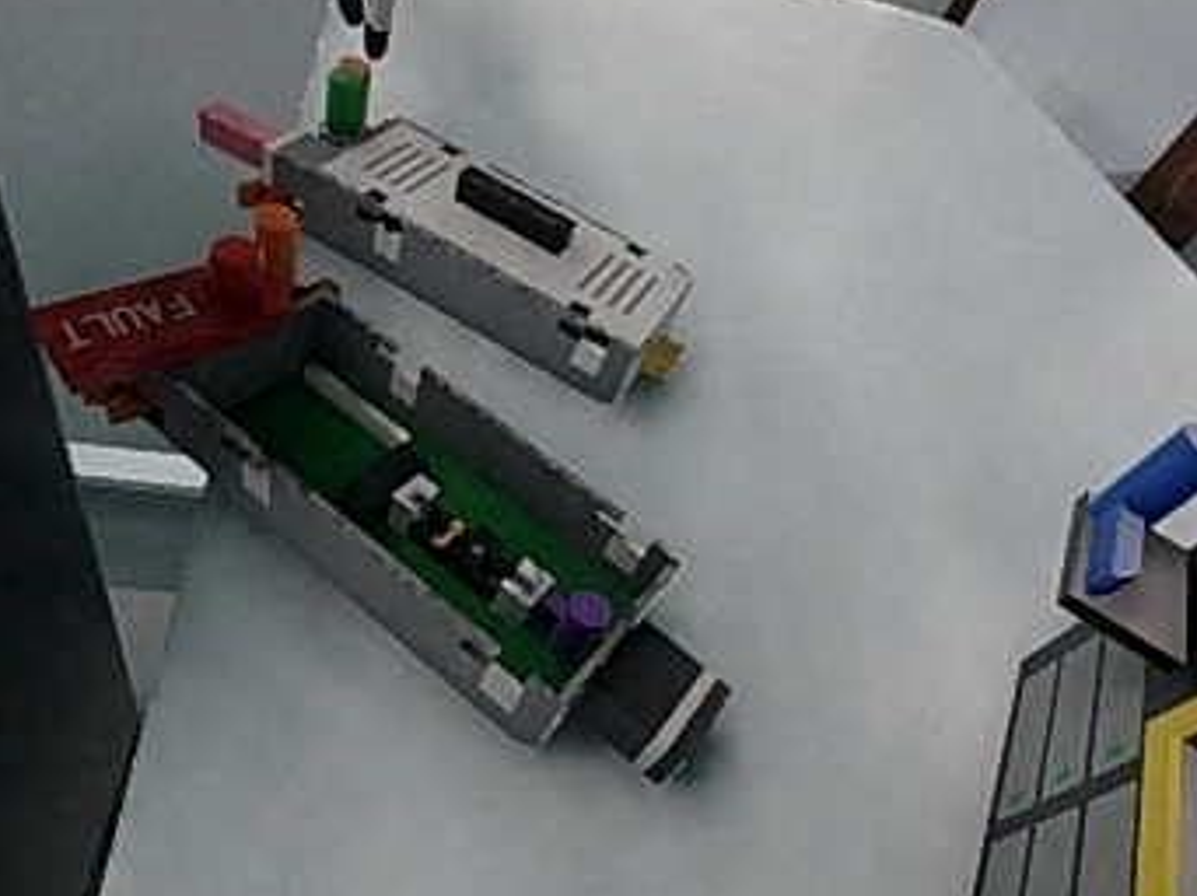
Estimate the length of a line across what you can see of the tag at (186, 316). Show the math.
True size ≈ 7.3 cm
Endpoints: (45, 353), (289, 291)
Size in pixels = √((289 - 45)² + (353 - 291)²) = 252 px
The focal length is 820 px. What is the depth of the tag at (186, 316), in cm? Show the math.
Distance = focal length × true size / size in pixels = 820 × 7.3 / 252 = 23.8 cm
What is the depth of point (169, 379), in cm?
24.4
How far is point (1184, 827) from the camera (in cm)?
18.3
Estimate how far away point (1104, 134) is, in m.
0.795
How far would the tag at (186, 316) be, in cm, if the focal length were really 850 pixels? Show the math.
Distance = focal length × true size / size in pixels = 850 × 7.3 / 252 = 24.6 cm
